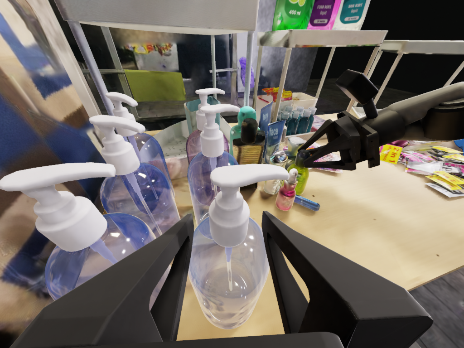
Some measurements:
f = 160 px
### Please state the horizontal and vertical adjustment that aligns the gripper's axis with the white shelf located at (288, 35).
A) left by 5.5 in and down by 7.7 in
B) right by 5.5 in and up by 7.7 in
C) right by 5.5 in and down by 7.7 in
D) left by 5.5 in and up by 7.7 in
B

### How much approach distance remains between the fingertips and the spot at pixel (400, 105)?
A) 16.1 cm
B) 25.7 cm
A

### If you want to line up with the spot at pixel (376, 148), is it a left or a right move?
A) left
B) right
B

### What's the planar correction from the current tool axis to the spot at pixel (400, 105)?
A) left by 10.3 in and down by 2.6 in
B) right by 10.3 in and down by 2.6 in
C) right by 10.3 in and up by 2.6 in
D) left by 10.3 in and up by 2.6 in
C

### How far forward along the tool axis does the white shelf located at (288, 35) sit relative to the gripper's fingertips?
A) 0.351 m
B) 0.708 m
A

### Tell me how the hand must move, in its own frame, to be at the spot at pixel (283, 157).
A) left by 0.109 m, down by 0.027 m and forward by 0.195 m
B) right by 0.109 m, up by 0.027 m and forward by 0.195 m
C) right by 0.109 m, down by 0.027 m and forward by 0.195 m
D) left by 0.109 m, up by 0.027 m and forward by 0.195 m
C

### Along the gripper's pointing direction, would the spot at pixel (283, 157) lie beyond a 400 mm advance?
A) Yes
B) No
B

